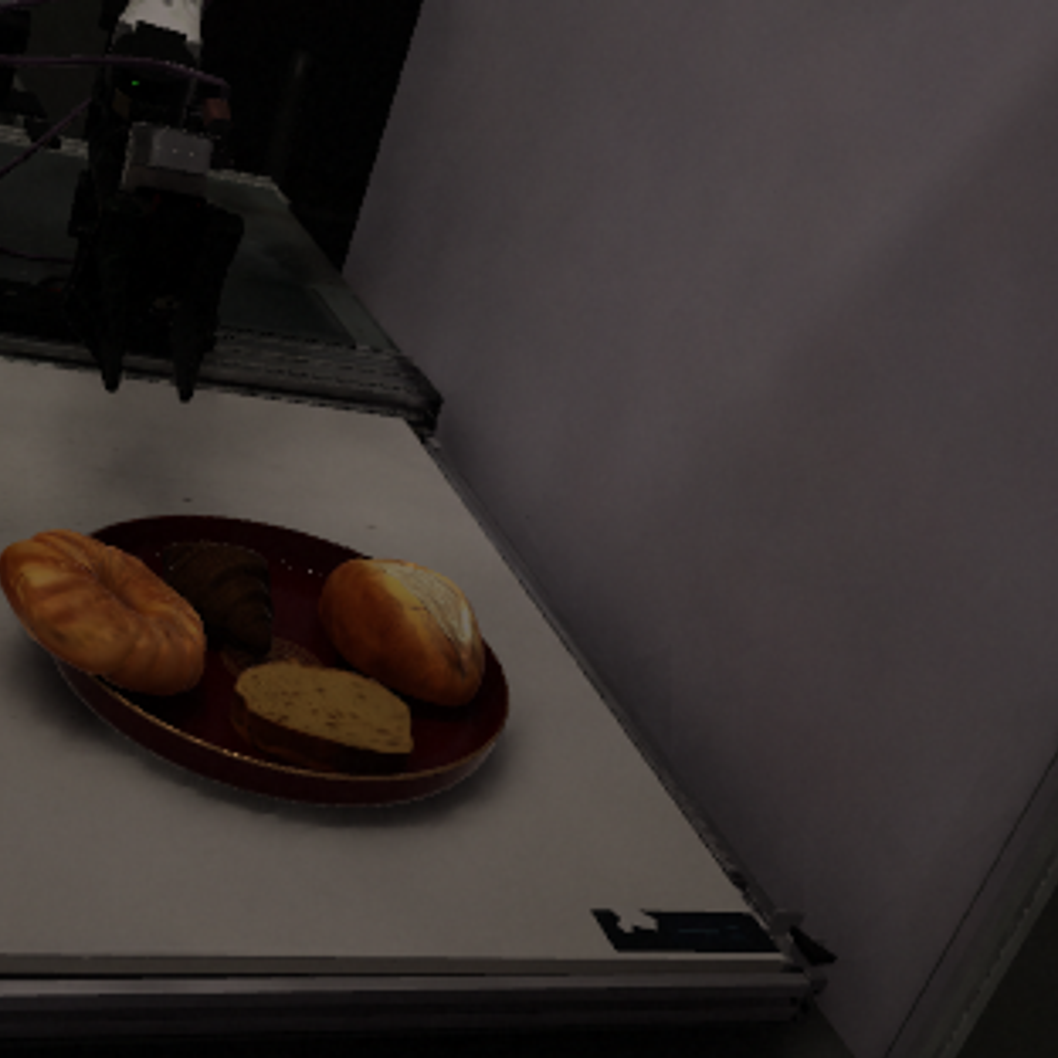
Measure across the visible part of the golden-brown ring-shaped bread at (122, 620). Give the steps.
Actual size ≈ 13.2 cm
Opposite edges: (0, 559), (203, 661)
Apparent size = √((203 - 0)² + (661 - 559)²) = 227 px
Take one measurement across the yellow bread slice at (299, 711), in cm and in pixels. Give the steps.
Actual size ≈ 11.1 cm
Opposite edges: (234, 693), (413, 743)
Apparent size = √((413 - 234)² + (743 - 693)²) = 186 px
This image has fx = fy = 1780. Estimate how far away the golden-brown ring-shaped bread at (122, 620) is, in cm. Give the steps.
Depth = focal length · actual size / apparent size = 1780 · 13.2 / 227 = 103.5 cm
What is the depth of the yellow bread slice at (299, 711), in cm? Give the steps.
Depth = focal length · actual size / apparent size = 1780 · 11.1 / 186 = 106.2 cm
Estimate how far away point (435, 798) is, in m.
1.07
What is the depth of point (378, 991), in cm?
92.6
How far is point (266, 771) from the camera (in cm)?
99.9
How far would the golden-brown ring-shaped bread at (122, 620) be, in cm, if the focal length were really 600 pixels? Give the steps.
Depth = focal length · actual size / apparent size = 600 · 13.2 / 227 = 34.9 cm
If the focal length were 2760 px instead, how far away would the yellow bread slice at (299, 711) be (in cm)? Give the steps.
Depth = focal length · actual size / apparent size = 2760 · 11.1 / 186 = 164.7 cm
